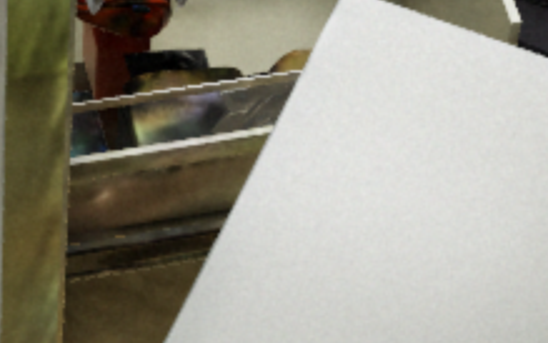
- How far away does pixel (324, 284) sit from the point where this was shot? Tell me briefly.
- About 9.5 feet from the camera.
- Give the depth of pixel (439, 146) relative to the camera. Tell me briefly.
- About 9.7 feet from the camera.
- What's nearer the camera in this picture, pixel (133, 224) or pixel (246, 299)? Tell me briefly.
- The nearer one is pixel (246, 299).
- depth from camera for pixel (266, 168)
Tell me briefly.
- Depth: 9.7 feet.
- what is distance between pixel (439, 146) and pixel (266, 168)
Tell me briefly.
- Looks like 0.5 feet.
